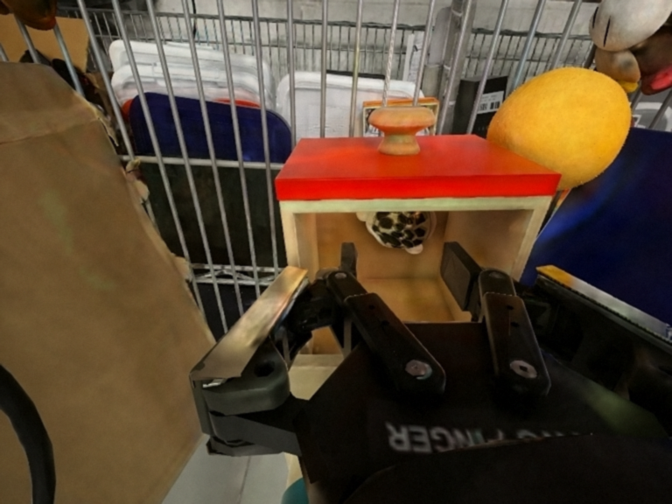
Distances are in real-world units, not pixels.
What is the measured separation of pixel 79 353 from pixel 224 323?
12.4cm

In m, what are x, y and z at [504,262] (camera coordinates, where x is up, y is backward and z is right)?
(-0.005, -0.143, 0.084)

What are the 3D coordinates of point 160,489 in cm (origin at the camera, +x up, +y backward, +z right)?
(-22.8, -27.4, -16.9)

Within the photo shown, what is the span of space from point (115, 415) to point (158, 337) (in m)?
0.06

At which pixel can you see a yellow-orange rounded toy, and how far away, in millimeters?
(569, 141), 138 millimeters

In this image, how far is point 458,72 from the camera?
2.078ft

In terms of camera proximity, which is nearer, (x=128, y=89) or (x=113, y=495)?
(x=113, y=495)

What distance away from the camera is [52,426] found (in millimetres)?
178

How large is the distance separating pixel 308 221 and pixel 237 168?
0.45m

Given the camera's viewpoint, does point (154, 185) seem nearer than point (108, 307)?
No

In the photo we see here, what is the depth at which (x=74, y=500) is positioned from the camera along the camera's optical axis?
7.86 inches

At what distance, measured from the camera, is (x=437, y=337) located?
8.9 cm

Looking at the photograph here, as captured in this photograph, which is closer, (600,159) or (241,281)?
(600,159)

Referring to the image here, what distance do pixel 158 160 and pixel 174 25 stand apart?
0.81 meters

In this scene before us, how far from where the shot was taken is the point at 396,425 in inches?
2.48

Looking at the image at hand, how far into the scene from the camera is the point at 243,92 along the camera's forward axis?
0.53 metres

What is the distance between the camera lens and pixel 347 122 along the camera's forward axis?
0.57m

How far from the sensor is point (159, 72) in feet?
1.71
